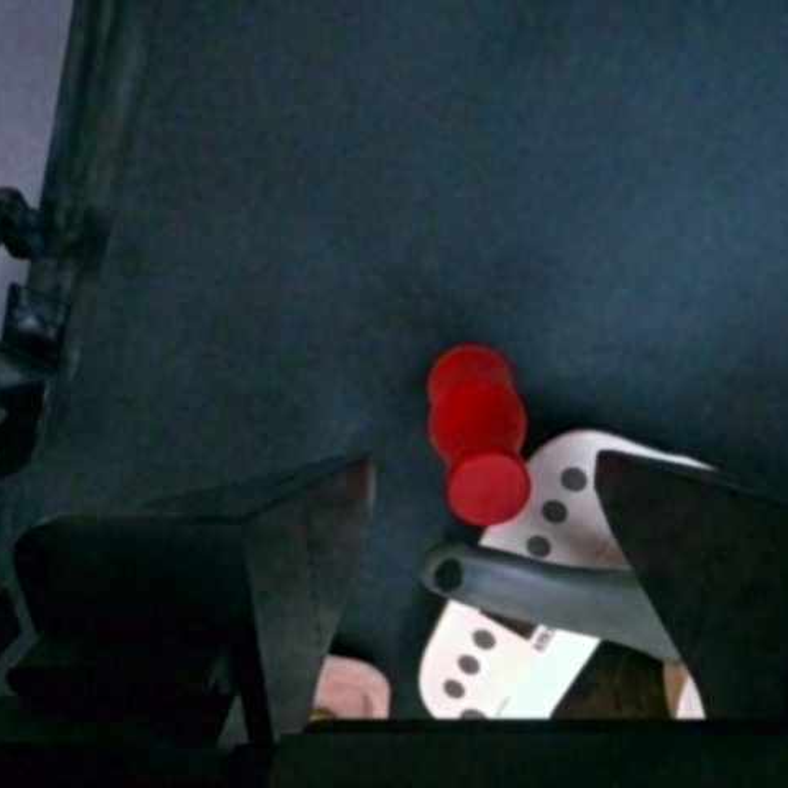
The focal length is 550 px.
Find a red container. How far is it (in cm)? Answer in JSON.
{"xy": [486, 468], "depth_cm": 13.1}
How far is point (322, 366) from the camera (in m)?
0.199
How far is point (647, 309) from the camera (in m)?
0.193
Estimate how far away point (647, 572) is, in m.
0.112
